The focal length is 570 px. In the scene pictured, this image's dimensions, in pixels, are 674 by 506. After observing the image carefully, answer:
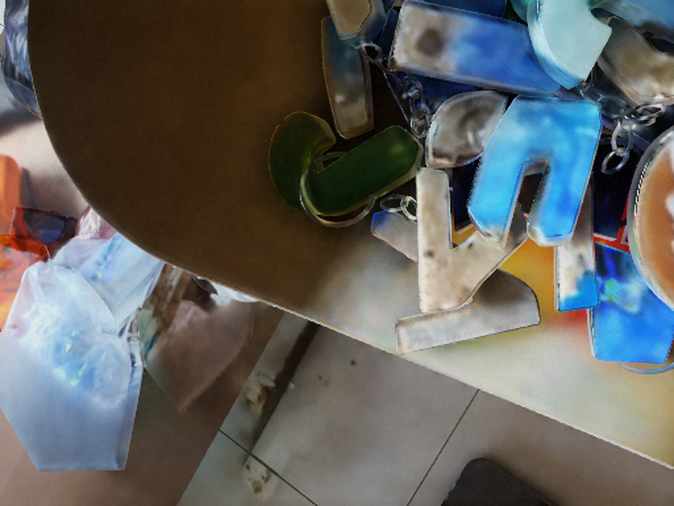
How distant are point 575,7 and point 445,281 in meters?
0.07

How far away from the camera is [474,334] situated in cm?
14.9

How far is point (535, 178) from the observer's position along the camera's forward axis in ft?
0.48

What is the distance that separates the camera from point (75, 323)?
0.76 m

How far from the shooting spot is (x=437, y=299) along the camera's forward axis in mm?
143

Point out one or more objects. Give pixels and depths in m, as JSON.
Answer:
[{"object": "white plastic bag", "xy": [62, 336], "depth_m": 0.760}]

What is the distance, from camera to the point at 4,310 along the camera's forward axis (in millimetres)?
875

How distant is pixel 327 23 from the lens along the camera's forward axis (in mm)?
167

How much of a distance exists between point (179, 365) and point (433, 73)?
0.70 metres

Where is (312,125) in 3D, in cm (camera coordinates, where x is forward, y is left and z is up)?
(16.4, 0.7, 3.7)

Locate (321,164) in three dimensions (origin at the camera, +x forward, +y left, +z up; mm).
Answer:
(171, 5, 27)

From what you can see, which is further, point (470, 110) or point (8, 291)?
point (8, 291)

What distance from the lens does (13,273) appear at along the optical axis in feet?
2.90

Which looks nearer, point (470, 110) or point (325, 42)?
point (470, 110)

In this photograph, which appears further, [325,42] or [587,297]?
[325,42]

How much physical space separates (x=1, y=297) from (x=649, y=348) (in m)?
0.95

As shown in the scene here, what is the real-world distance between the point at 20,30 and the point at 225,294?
0.52 m

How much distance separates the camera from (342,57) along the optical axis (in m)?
0.17
